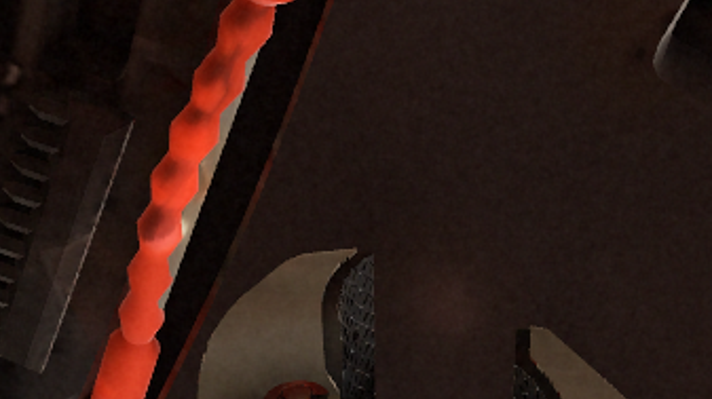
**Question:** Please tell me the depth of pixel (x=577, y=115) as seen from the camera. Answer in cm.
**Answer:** Seen from the camera, pixel (x=577, y=115) lies at a depth of 21.4 centimetres.

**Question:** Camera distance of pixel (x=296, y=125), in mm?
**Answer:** Relative to the camera, pixel (x=296, y=125) sits at a depth of 227 millimetres.

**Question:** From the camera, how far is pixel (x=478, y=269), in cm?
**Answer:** The range from the camera to pixel (x=478, y=269) is 23.5 centimetres.

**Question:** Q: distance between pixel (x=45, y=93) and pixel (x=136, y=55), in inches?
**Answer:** The estimated distance from pixel (x=136, y=55) to pixel (x=45, y=93) is 0.9 inches.

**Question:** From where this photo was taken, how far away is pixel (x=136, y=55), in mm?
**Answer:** Seen from the camera, pixel (x=136, y=55) lies at a depth of 227 millimetres.

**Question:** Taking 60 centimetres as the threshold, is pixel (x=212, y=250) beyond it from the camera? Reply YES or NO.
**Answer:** NO

